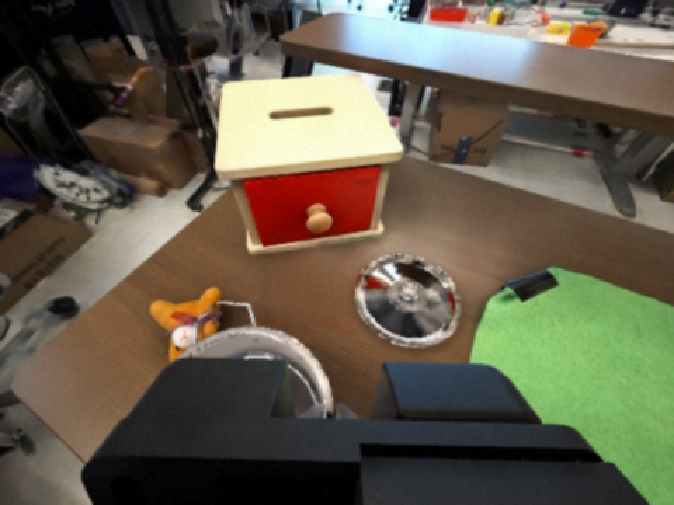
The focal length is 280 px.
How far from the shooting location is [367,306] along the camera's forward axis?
260 mm

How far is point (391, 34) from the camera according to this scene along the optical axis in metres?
0.345

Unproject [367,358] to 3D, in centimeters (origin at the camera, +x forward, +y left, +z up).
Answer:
(23.3, -2.4, -8.8)

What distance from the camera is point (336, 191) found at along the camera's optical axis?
0.248m

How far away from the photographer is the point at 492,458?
3.3cm

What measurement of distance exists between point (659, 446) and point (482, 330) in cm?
12.6

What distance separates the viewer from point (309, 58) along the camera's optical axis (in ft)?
1.065

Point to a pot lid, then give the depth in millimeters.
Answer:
[423, 292], 267 millimeters

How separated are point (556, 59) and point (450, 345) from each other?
31.4cm

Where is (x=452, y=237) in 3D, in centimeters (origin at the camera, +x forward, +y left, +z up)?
(31.5, -12.7, 1.6)

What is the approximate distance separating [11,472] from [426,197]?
1.241m

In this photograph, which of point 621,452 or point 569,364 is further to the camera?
point 569,364

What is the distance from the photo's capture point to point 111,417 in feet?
0.661

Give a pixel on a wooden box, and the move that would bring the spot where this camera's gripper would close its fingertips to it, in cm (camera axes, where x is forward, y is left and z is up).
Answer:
(289,195), offset (9.6, 3.6, 12.9)

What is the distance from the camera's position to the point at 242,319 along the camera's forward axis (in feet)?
0.823

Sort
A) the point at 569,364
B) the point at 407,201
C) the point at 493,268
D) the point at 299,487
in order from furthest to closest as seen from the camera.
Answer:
the point at 407,201
the point at 493,268
the point at 569,364
the point at 299,487

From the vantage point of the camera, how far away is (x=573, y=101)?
246 millimetres

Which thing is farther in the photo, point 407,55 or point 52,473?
point 52,473

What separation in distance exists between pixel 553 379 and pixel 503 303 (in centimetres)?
6.5
